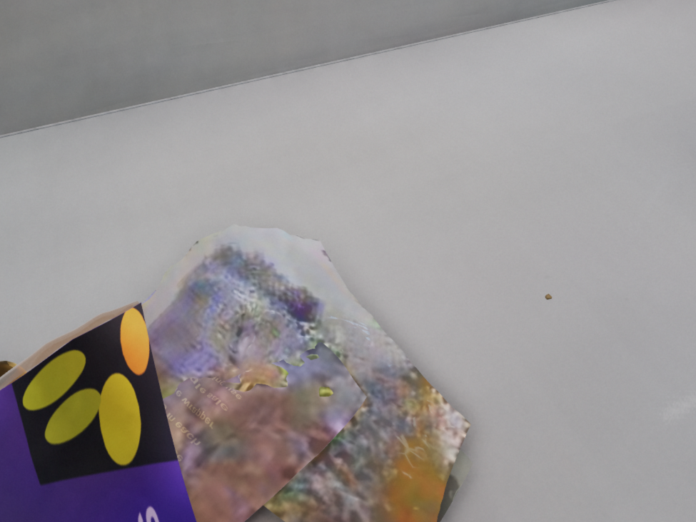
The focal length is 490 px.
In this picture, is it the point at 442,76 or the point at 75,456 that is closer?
the point at 75,456

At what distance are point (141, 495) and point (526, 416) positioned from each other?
9.2cm

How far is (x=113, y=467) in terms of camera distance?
0.213 ft

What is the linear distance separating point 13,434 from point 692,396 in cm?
14.6

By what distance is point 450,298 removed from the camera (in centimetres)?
14.7

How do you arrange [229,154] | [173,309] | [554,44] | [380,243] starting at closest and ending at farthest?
[173,309] → [380,243] → [229,154] → [554,44]

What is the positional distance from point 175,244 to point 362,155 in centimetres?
8.2

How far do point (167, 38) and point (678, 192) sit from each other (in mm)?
214

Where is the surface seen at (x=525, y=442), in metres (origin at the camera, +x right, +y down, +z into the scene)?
(0.041, 0.043, 0.117)

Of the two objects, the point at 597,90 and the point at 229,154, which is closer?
the point at 229,154

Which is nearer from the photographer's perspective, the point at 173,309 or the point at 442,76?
the point at 173,309

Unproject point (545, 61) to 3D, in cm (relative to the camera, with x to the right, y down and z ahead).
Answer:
(10.1, -10.3, 25.6)

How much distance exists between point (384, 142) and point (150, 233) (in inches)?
3.93

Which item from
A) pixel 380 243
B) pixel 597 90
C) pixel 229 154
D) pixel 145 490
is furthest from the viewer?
pixel 597 90

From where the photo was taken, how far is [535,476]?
0.365 ft

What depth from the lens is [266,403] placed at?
0.115 metres

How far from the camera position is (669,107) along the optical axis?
22.4 centimetres

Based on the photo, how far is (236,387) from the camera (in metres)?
0.116

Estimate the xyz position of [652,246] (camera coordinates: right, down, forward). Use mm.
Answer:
(98, -5, 162)

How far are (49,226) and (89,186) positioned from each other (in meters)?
0.023

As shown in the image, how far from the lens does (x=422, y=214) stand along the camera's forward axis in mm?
173

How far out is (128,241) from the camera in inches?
6.39

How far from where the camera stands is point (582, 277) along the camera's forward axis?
0.153 metres
